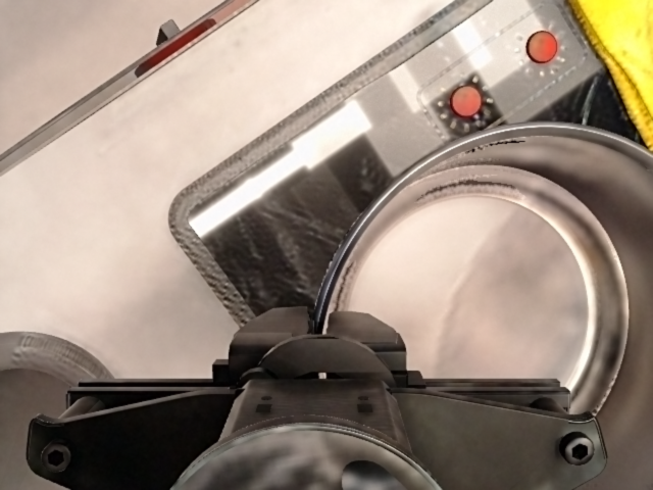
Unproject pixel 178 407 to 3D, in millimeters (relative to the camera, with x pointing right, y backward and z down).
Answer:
(-26, -136, 28)

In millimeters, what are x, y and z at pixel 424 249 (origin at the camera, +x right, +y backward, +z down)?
(29, -231, 1)

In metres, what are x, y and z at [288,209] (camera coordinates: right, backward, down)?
(-0.014, -0.295, -0.013)

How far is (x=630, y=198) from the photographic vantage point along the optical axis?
0.215 metres

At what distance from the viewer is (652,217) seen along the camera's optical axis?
214 millimetres

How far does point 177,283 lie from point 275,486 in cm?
21.2

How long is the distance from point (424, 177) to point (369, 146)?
7.9 centimetres

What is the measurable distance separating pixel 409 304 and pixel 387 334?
7.2 centimetres

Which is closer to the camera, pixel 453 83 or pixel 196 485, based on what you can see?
pixel 196 485

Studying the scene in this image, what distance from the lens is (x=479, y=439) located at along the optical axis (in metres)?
0.136

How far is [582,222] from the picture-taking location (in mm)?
235

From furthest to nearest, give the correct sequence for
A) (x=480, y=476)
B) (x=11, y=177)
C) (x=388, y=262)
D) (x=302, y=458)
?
(x=11, y=177), (x=388, y=262), (x=480, y=476), (x=302, y=458)

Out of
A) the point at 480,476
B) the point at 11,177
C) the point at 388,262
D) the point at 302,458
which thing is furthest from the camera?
the point at 11,177

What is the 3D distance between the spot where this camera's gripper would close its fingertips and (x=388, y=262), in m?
0.042

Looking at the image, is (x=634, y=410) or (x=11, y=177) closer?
(x=634, y=410)

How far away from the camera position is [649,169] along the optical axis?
0.194 meters

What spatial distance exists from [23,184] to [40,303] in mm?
44

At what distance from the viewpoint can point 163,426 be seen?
0.136m

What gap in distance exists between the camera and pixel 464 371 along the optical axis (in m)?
0.238

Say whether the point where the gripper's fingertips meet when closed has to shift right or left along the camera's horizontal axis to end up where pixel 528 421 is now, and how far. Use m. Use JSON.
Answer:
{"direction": "right", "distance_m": 0.037}

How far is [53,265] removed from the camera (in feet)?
0.948

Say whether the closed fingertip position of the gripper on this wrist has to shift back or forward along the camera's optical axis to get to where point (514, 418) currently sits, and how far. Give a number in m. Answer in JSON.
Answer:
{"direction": "back", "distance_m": 0.065}

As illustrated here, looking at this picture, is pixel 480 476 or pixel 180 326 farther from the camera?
pixel 180 326

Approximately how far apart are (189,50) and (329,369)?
17.9 cm

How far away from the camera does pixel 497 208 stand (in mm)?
234

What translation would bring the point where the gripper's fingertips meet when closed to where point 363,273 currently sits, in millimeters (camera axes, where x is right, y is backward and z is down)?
(13, -27, -21)
